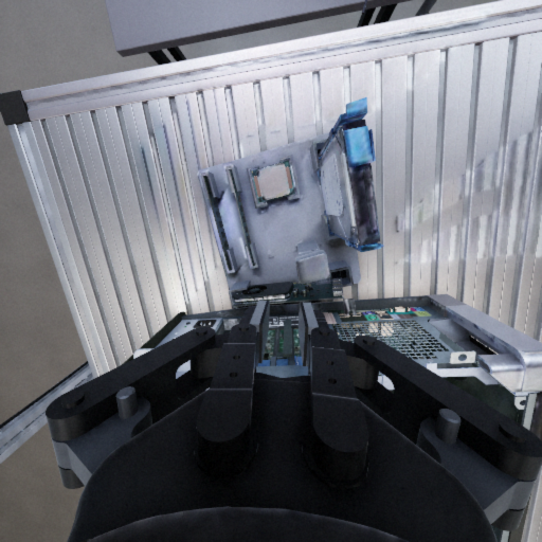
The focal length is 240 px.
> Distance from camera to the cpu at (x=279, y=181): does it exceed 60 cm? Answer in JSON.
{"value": false}
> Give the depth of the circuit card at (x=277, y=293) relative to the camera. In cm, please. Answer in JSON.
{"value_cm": 30.9}
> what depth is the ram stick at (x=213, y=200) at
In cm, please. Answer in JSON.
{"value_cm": 34.1}
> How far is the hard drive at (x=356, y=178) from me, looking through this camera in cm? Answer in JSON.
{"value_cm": 19.5}
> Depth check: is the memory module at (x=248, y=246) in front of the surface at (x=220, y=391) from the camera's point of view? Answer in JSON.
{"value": false}
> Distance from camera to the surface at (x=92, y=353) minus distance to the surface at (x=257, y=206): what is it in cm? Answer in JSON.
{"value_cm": 10.6}
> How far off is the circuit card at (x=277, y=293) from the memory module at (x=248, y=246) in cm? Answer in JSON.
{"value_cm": 8.5}
